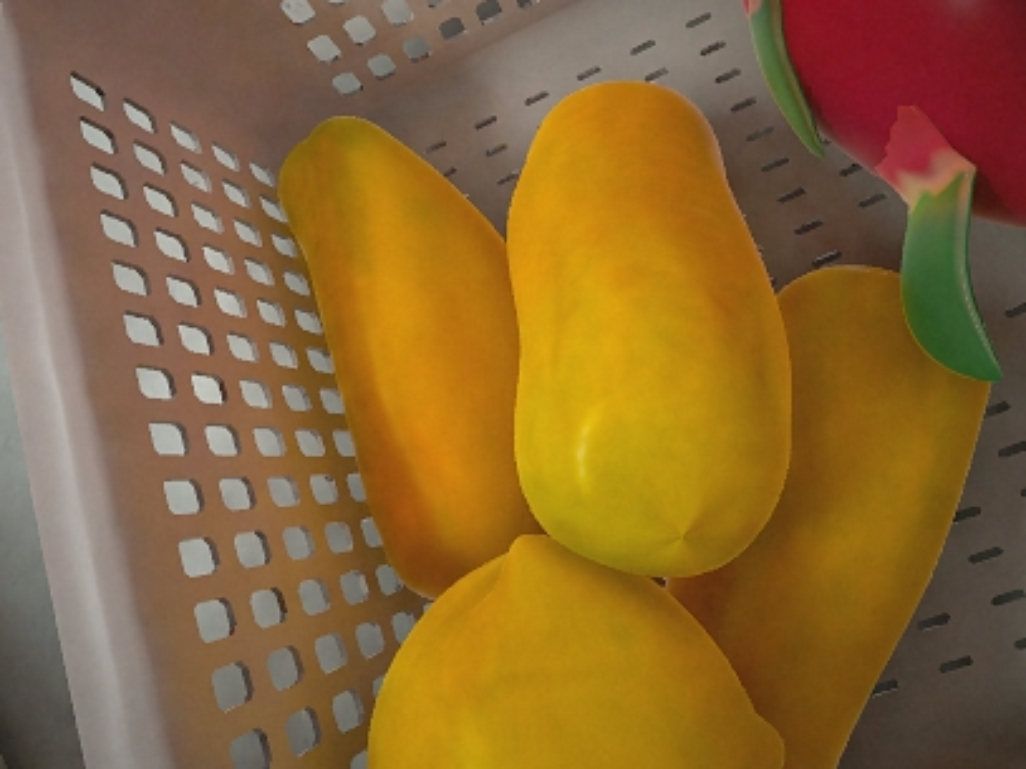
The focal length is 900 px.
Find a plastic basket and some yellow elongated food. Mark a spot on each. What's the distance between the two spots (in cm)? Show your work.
Plastic basket: pixel (84, 11), depth ≈ 18.7 cm
Yellow elongated food: pixel (608, 452), depth ≈ 13.1 cm
Difference in the image plane ≈ 12.8 cm
Depth difference = 18.7 − 13.1 = 5.6 cm
Total distance = √(difference in the image plane² + depth difference²) = √(12.8² + 5.6²) = 14.0 cm
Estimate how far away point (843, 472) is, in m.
0.159
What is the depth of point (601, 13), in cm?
24.1
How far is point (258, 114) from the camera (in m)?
0.233
